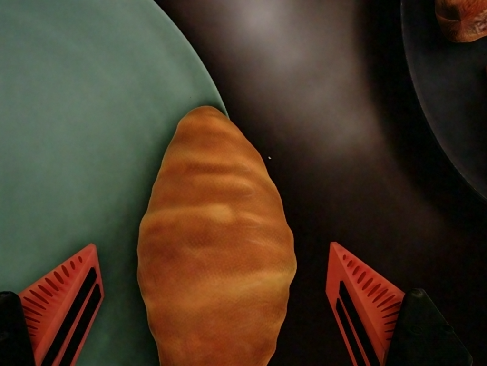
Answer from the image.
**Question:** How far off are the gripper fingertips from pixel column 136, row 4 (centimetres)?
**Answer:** 13.1cm

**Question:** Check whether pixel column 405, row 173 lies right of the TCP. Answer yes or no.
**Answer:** Yes

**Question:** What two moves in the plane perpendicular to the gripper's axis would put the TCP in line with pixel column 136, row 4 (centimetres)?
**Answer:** Left by 3.9cm; up by 10.4cm

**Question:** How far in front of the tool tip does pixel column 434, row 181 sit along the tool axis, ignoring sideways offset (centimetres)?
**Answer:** 12.7cm

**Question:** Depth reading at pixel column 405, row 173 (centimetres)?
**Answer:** 31.7cm

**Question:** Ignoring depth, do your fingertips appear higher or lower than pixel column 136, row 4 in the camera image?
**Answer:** Lower

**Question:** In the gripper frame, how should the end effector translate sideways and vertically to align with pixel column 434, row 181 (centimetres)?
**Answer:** Right by 15.8cm; down by 1.9cm

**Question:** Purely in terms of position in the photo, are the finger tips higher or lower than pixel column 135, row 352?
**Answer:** Higher

